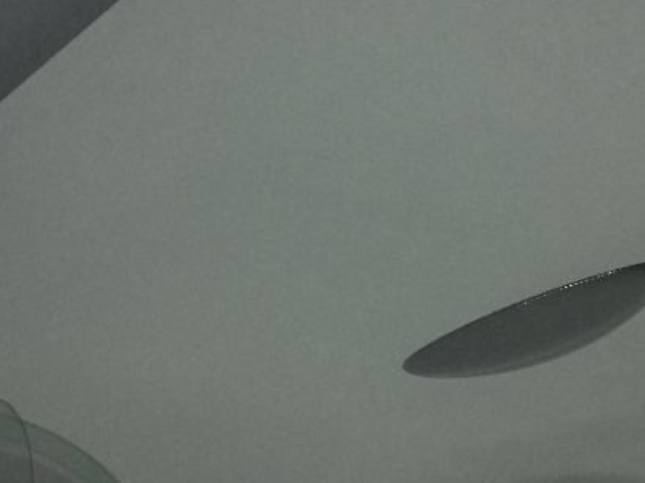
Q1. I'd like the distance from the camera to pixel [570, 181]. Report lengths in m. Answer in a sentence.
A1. The camera is separated from pixel [570, 181] by 0.688 m.

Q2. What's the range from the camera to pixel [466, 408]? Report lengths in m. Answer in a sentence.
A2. Relative to the camera, pixel [466, 408] sits at a depth of 0.624 m.

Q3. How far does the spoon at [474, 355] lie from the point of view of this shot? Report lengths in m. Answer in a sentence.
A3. The spoon at [474, 355] is at a depth of 0.568 m.

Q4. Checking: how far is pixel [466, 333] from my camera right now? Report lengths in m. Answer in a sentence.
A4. The camera sees pixel [466, 333] at a depth of 0.564 m.

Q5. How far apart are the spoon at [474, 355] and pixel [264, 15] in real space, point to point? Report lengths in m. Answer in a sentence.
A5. The segment joining the spoon at [474, 355] and pixel [264, 15] has a length of 0.202 m.

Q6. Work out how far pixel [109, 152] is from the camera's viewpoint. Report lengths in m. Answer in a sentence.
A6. The range from the camera to pixel [109, 152] is 0.712 m.

